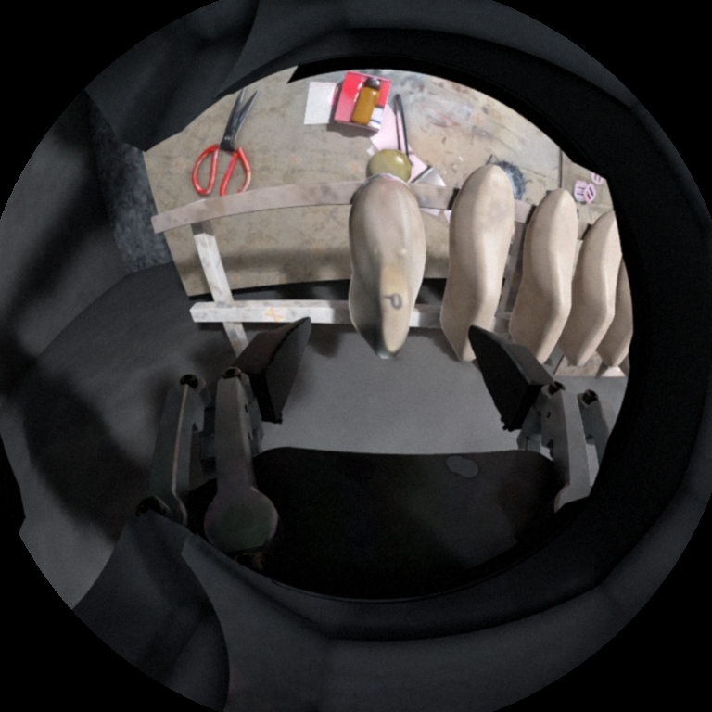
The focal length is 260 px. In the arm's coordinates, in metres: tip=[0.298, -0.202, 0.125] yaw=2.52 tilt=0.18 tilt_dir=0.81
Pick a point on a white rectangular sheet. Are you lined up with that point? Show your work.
White rectangular sheet: at (319, 108)
Spot straight below the gripper: (388, 262)
Gap right in the picture ≈ -0.114 m
Gap up in the picture ≈ 0.185 m
Picture right, in the arm's axes = (cos(yaw), sin(yaw)) = (cos(2.52), sin(2.52)) = (-0.813, 0.582)
Picture up, in the arm's axes = (-sin(yaw), cos(yaw)) = (-0.582, -0.813)
Move = gap right × picture right + gap up × picture up = -0.114 × (-0.813, 0.582) + 0.185 × (-0.582, -0.813) = (-0.015, -0.217) m
New position = tip + move = (0.298, -0.202) + (-0.015, -0.217) = (0.283, -0.419) m
Length of the move = √((-0.015)² + (-0.217)²) = 0.218 m
Lined up (within 0.02 m)? 0.218 ≥ 0.02, so no
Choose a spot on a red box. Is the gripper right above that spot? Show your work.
Red box: at (354, 82)
Spot straight below the gripper: (388, 262)
Gap right in the picture ≈ -0.052 m
Gap up in the picture ≈ 0.224 m
Picture right, in the arm's axes = (cos(yaw), sin(yaw)) = (cos(2.52), sin(2.52)) = (-0.813, 0.582)
Picture up, in the arm's axes = (-sin(yaw), cos(yaw)) = (-0.582, -0.813)
Move = gap right × picture right + gap up × picture up = -0.052 × (-0.813, 0.582) + 0.224 × (-0.582, -0.813) = (-0.088, -0.212) m
New position = tip + move = (0.298, -0.202) + (-0.088, -0.212) = (0.210, -0.414) m
Length of the move = √((-0.088)² + (-0.212)²) = 0.230 m
Lined up (within 0.02 m)? 0.230 ≥ 0.02, so no
